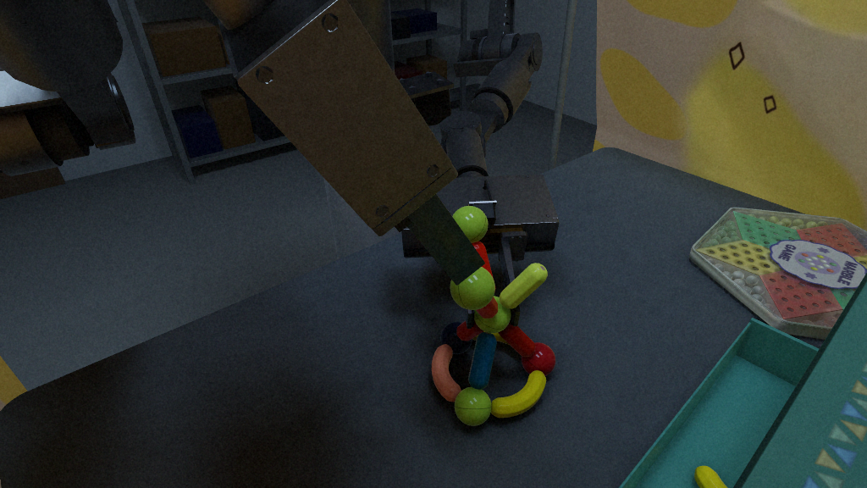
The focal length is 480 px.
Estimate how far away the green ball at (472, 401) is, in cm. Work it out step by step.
True span: about 3.3 cm
Endpoints: (472, 388), (472, 426)
Span in the image = 426 - 388 = 38 px
Distance from the camera = focal length * true span / span in the image = 480 * 3.3 / 38 = 41.7 cm
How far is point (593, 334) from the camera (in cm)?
53.8
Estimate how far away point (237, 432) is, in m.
0.444
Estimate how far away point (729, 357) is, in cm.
47.0
